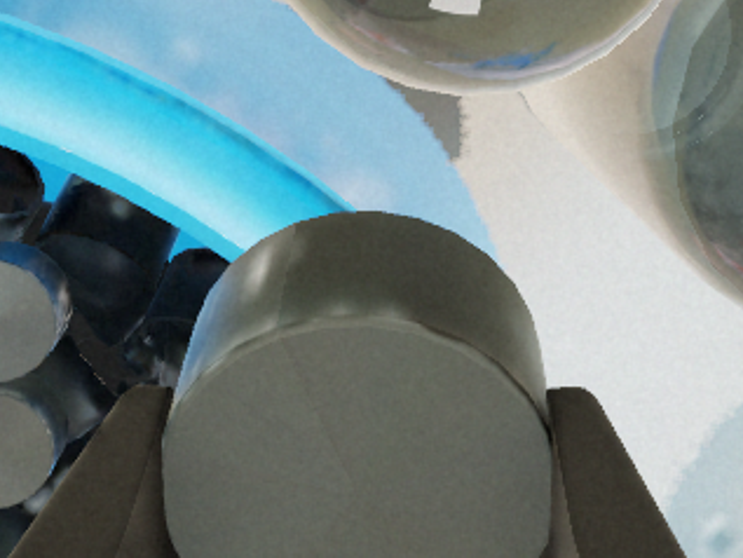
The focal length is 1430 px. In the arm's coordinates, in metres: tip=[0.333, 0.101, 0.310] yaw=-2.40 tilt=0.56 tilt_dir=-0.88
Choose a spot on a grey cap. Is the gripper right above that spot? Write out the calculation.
Grey cap: pixel (15, 291)
Going straight down, the gripper lands at: (362, 67)
Gap right in the picture ≈ -0.075 m
Gap up in the picture ≈ -0.042 m
Picture right, in the arm's axes = (cos(yaw), sin(yaw)) = (cos(-2.40), sin(-2.40)) = (-0.737, -0.675)
Picture up, in the arm's axes = (-sin(yaw), cos(yaw)) = (0.675, -0.737)
Move = gap right × picture right + gap up × picture up = -0.075 × (-0.737, -0.675) + (-0.042) × (0.675, -0.737) = (0.027, 0.082) m
New position = tip + move = (0.333, 0.101) + (0.027, 0.082) = (0.360, 0.183) m
Distance to move = √(0.027² + 0.082²) = 0.086 m
Lined up (within 0.02 m)? 0.086 ≥ 0.02, so no
